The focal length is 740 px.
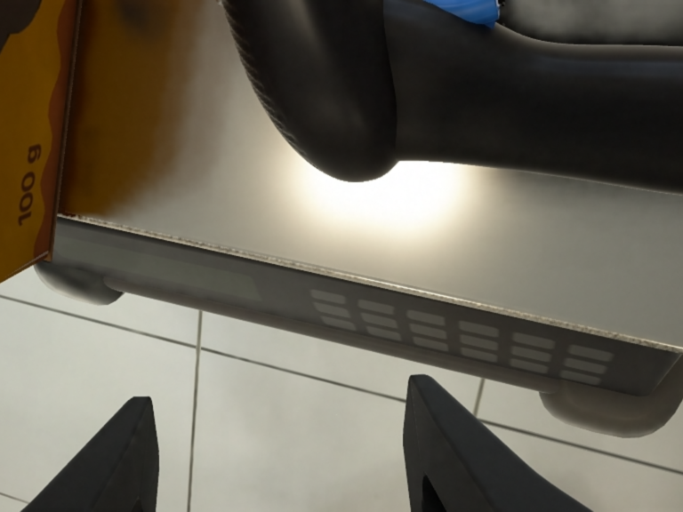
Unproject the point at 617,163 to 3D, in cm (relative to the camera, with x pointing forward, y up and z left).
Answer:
(20.5, 2.5, -7.5)

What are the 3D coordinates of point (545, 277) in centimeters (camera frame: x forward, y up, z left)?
(25.9, -0.8, -7.0)

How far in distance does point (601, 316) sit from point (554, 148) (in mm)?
79

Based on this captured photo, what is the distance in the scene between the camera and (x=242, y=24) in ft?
0.64

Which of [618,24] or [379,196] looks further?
[379,196]

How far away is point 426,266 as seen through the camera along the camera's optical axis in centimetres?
26.8

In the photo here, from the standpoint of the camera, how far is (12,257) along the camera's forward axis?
281mm

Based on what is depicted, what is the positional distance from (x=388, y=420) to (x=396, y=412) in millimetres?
24

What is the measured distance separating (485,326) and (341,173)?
0.418 feet

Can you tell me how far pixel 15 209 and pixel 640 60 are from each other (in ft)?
0.71

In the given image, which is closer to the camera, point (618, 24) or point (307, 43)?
point (307, 43)

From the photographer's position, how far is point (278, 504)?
1604mm

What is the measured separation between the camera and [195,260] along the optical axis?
33.8 centimetres

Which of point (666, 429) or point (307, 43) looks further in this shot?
point (666, 429)

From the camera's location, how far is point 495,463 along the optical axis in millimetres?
81

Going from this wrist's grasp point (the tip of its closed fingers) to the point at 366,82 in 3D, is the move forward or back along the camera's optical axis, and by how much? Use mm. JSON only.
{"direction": "forward", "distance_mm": 83}

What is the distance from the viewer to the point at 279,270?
321 millimetres

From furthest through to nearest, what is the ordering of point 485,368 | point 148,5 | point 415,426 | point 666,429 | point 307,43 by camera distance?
point 666,429 → point 485,368 → point 148,5 → point 307,43 → point 415,426

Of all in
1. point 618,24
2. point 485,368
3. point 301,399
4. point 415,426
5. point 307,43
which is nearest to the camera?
point 415,426

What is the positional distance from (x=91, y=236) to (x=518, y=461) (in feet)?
0.99

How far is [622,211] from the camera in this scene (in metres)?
0.24

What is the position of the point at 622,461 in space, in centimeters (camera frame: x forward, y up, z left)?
(136.7, -37.3, -50.9)

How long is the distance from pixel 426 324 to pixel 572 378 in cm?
7.6

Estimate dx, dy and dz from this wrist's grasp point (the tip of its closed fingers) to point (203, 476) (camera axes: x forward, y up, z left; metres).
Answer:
(1.518, -0.470, 0.300)

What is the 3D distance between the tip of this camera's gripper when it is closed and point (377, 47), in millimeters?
117

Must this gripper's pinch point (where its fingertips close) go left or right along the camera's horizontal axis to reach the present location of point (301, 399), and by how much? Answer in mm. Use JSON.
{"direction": "left", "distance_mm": 73}

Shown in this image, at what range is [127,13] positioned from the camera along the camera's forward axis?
0.866 ft
